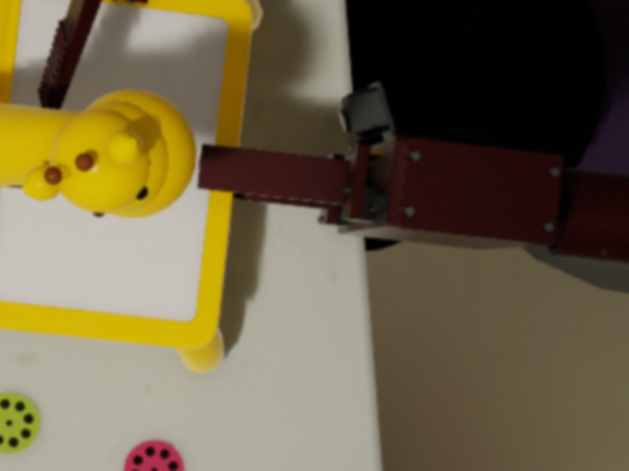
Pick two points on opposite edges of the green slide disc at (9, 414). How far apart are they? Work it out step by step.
True span ≈ 3.4 cm
Opposite edges: (9, 393), (9, 453)
Span in pixels = 453 − 393 = 60 px
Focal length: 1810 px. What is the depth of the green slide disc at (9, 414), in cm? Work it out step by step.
Depth = focal length × true span / span in pixels = 1810 × 3.4 / 60 = 102.6 cm
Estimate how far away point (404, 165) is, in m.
0.862
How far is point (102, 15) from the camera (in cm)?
92.9
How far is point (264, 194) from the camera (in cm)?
90.4
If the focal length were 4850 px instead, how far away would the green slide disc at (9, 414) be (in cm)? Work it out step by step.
Depth = focal length × true span / span in pixels = 4850 × 3.4 / 60 = 274.8 cm
